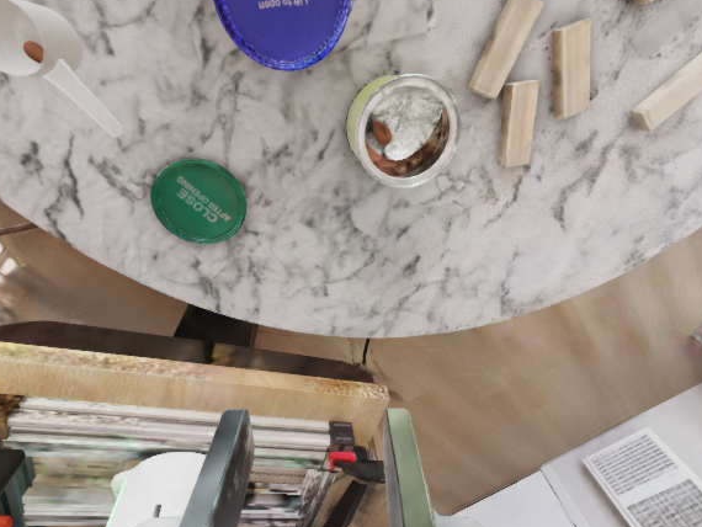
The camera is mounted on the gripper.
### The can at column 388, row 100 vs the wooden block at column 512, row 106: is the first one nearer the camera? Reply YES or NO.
YES

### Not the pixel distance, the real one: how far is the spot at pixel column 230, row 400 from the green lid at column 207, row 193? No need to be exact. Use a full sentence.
The segment joining the spot at pixel column 230, row 400 and the green lid at column 207, row 193 has a length of 33 centimetres.

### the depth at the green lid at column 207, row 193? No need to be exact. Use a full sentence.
In this image, the depth of the green lid at column 207, row 193 is roughly 32 centimetres.

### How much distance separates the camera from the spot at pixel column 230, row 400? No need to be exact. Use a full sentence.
The spot at pixel column 230, row 400 has a depth from the camera of 50 centimetres.

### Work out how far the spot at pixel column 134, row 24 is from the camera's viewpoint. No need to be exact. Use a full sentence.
Seen from the camera, the spot at pixel column 134, row 24 lies at a depth of 25 centimetres.

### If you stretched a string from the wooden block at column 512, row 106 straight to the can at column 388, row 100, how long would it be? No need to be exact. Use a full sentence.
The distance from the wooden block at column 512, row 106 to the can at column 388, row 100 is 13 centimetres.

